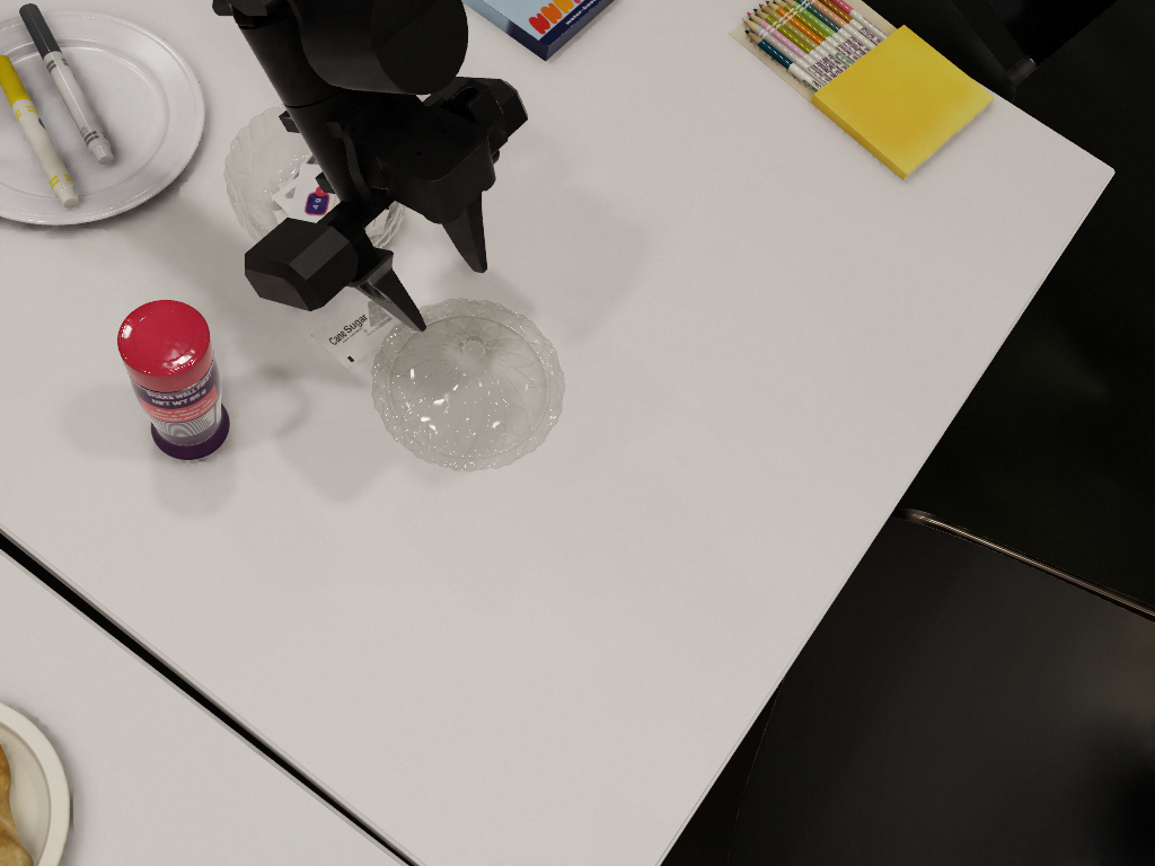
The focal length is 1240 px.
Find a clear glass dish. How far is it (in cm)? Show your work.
Location: (443, 401)
Edge pixels: (372, 385), (565, 385)
Size in pixels = 565 - 372 = 193 px
Actual size: about 12.9 cm
Distance = focal length * actual size / size in pixels = 1240 * 12.9 / 193 = 82.9 cm
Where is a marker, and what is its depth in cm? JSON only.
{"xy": [45, 143], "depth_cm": 84.9}
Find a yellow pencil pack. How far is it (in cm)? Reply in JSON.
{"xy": [908, 85], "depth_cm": 100.2}
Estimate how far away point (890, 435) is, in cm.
87.2
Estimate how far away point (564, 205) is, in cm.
91.5
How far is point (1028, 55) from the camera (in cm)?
134.1
